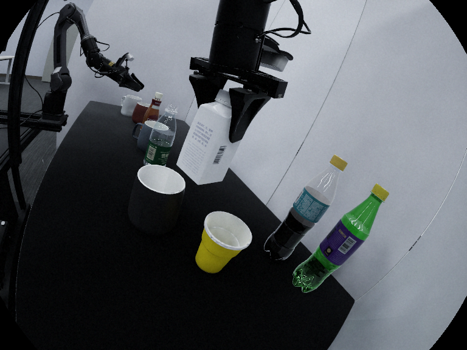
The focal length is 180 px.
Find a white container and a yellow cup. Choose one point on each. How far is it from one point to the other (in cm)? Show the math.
White container: pixel (208, 141), depth ~ 21.8 cm
Yellow cup: pixel (231, 230), depth ~ 28.5 cm
Gap across the image ~ 13.4 cm
Depth gap = 28.5 - 21.8 = 6.7 cm
Straight-line distance = sqrt(gap across the image**2 + depth gap**2) = sqrt(13.4**2 + 6.7**2) = 15.0 cm
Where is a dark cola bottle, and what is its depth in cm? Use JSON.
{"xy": [283, 240], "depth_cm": 32.9}
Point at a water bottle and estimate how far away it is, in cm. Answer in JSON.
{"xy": [154, 149], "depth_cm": 40.0}
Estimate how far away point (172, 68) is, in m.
0.87
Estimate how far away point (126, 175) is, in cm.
37.2
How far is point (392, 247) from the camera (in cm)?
26.7
